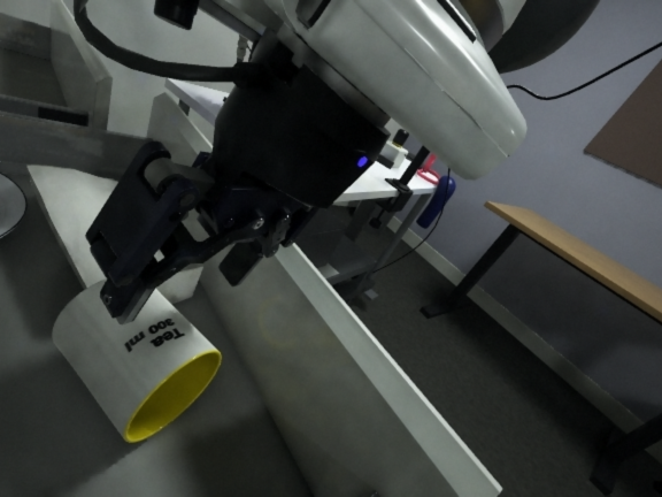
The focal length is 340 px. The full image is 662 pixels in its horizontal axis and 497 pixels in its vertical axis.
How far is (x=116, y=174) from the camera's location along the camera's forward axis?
482mm

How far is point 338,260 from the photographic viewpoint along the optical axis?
1427 mm

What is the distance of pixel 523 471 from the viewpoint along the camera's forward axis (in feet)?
4.685

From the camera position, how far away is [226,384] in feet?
1.012

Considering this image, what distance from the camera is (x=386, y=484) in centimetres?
22.2

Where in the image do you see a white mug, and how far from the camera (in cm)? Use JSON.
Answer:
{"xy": [146, 390], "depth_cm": 20.1}

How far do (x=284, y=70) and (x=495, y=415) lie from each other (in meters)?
1.872

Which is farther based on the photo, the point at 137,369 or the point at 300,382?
the point at 300,382

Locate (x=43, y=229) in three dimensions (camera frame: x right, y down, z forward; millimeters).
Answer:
(-322, -21, 348)

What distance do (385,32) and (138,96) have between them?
1.833 metres

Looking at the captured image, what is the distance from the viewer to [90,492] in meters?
0.202

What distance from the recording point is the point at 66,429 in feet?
0.724

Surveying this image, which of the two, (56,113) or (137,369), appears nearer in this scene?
(137,369)

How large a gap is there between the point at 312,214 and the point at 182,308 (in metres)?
0.205

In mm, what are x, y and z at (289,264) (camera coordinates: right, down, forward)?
(-38, 13, 289)

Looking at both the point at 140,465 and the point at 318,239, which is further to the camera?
the point at 318,239

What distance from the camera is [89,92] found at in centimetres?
47.6

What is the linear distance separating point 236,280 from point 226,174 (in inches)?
5.00
